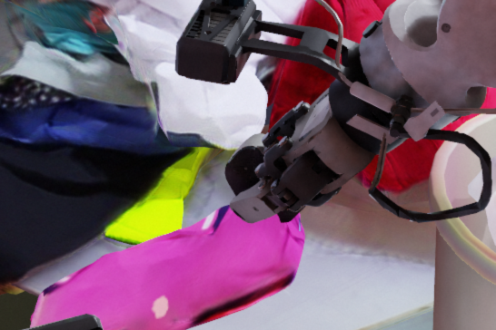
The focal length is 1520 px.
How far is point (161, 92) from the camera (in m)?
1.473
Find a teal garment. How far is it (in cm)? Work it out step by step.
Position in the image: (77, 51)
Endpoints: (59, 57), (69, 29)
Size in pixels = √((69 − 59)² + (57 − 29)²) = 30 px
Real size ≈ 3.0 cm
Depth = focal length × real size / size in pixels = 1520 × 3.0 / 30 = 152.0 cm
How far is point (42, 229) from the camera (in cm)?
146.8
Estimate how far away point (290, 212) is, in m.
1.029
